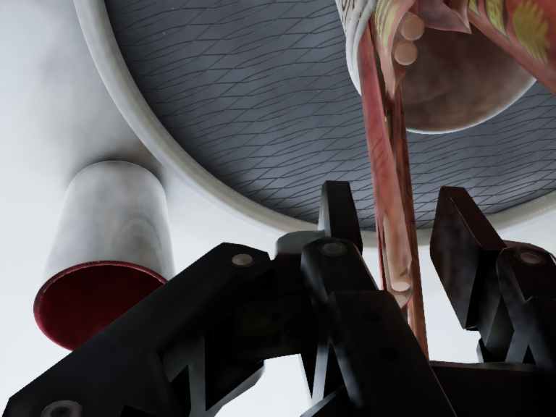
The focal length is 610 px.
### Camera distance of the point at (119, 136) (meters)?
Approx. 0.42 metres

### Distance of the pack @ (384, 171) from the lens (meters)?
Approx. 0.18 metres

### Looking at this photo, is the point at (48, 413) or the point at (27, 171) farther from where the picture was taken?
The point at (27, 171)

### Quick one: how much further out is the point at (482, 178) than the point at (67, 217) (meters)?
Approx. 0.07 metres

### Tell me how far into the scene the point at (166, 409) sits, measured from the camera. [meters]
Approx. 0.08 metres

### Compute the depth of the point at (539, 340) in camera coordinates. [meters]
Approx. 0.10 metres

